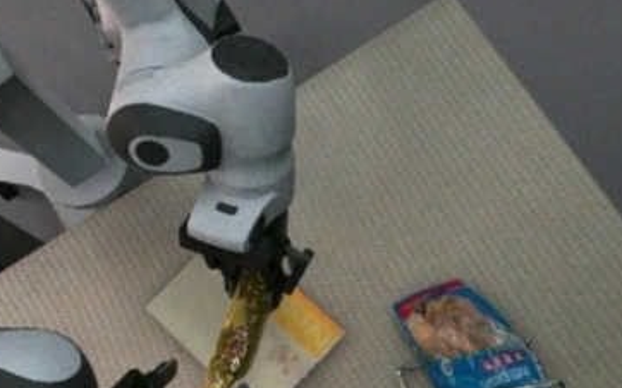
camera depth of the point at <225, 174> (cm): 101.1
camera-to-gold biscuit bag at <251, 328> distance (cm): 115.9
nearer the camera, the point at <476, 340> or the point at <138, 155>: point at <138, 155>
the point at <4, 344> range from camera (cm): 82.7
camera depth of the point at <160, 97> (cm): 95.6
